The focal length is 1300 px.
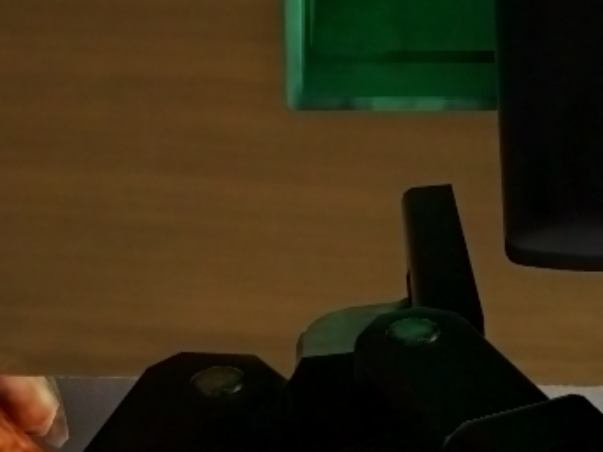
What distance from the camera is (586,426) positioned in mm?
95

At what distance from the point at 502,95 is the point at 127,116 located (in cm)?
9.7

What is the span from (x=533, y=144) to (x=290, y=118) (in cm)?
8.8

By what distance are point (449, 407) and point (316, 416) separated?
16 millimetres

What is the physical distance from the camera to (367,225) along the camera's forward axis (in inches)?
10.05

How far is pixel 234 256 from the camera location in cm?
25.9

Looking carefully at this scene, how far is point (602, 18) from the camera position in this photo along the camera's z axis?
156 mm

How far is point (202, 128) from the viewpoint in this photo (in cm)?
24.4

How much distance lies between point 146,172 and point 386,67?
83mm

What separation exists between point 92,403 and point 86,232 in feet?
2.353

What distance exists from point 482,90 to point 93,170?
0.099 m

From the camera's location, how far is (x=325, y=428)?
0.117m

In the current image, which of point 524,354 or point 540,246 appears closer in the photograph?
point 540,246

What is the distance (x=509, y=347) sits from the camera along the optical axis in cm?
27.2

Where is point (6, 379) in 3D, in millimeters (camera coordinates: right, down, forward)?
(-189, 99, 854)

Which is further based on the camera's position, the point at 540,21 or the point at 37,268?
the point at 37,268

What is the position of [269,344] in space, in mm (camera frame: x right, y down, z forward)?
(-7, 25, 271)

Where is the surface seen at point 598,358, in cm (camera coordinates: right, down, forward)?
(6.3, 2.8, 27.3)

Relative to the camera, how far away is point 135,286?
263 millimetres

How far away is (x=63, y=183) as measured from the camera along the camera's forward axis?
0.821 feet
